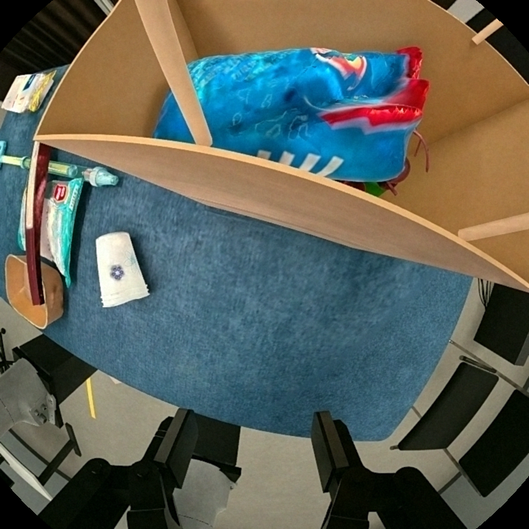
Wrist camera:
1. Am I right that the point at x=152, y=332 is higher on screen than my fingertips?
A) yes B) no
A)
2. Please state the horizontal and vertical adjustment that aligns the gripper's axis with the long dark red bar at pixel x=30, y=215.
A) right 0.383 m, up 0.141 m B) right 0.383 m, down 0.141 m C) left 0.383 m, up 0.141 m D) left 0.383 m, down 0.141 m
C)
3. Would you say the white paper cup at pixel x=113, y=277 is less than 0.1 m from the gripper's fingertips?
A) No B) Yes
A)
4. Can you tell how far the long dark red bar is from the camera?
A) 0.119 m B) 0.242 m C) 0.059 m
B)
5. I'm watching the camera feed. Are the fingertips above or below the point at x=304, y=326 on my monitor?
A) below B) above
A)
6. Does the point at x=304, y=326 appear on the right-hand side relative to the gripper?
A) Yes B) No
A)
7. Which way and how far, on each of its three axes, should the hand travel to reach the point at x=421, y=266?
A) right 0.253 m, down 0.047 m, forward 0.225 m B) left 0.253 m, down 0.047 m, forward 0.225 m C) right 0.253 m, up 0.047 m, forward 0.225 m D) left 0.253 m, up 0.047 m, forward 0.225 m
C)
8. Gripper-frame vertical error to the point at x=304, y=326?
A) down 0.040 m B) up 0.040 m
A)
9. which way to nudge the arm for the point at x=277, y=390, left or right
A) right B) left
A)
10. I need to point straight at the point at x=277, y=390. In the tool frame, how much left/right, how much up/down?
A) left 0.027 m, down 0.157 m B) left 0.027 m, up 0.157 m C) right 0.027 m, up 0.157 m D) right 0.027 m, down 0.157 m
D)
